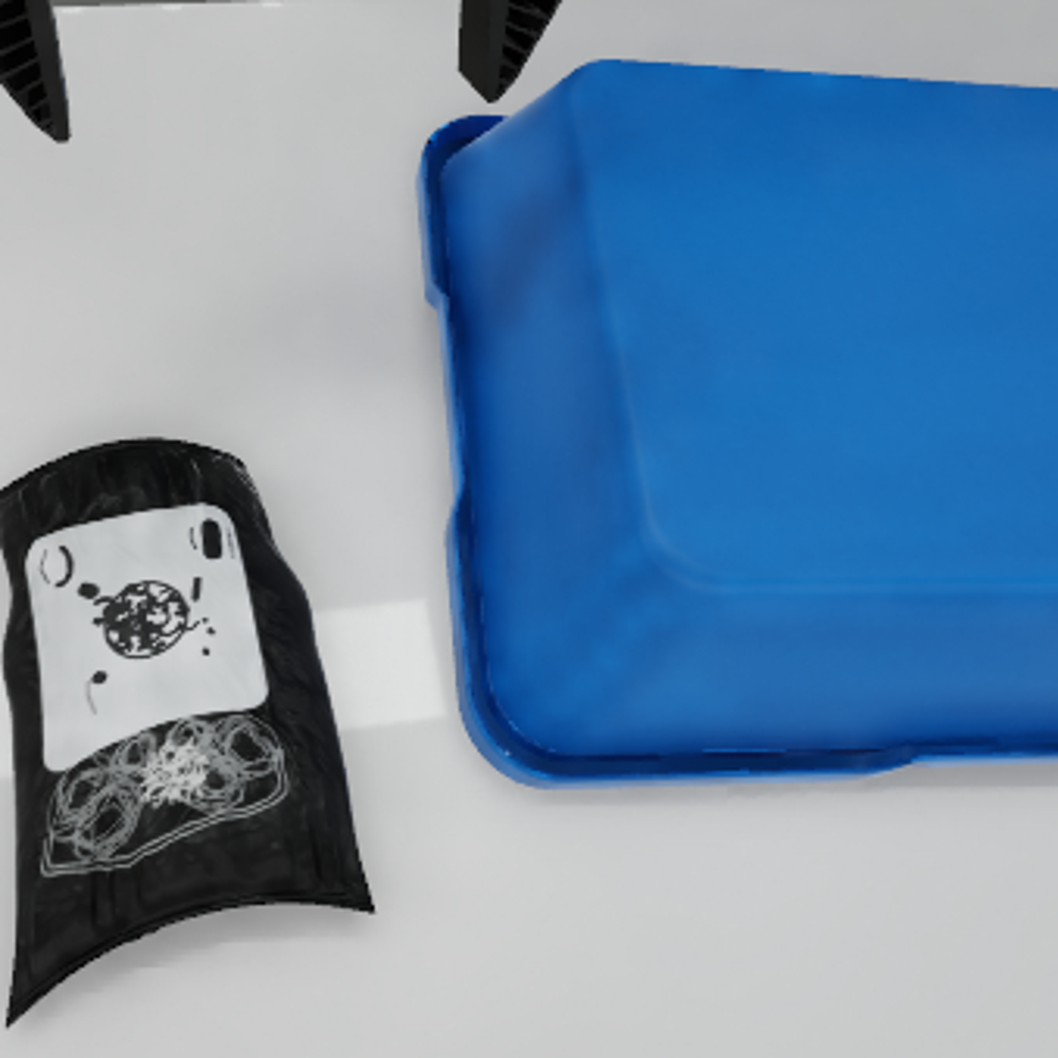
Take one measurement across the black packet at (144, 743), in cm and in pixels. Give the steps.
Physical size ~ 12.7 cm
Edge pixels: (84, 446), (181, 919)
Size in pixels = sqrt((181 - 84)**2 + (919 - 446)**2) = 483 px
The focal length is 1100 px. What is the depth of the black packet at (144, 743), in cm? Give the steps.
Distance = focal length * physical size / size in pixels = 1100 * 12.7 / 483 = 28.9 cm
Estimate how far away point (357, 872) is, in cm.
27.6
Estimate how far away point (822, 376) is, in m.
0.296
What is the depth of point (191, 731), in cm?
27.8
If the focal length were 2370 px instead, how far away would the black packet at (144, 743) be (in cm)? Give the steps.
Distance = focal length * physical size / size in pixels = 2370 * 12.7 / 483 = 62.3 cm
